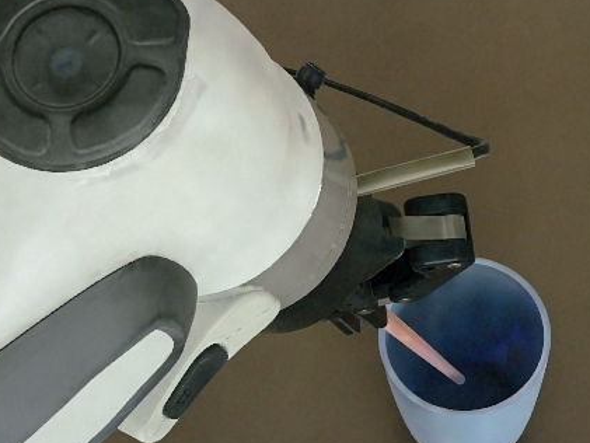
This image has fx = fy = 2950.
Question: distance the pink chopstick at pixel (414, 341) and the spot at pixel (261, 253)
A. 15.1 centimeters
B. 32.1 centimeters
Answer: B

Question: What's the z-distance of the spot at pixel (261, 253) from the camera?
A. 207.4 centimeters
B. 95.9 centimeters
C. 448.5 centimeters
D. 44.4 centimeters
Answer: B

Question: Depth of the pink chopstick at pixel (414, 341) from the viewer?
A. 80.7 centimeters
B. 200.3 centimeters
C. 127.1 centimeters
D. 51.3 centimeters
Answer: C

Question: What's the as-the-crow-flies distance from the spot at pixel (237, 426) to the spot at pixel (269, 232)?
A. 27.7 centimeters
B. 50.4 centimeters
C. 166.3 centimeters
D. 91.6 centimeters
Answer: B

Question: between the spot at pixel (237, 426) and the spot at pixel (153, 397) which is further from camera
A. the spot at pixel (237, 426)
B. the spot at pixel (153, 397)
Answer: A

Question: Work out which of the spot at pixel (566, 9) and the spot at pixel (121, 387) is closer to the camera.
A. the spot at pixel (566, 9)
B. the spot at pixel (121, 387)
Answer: B

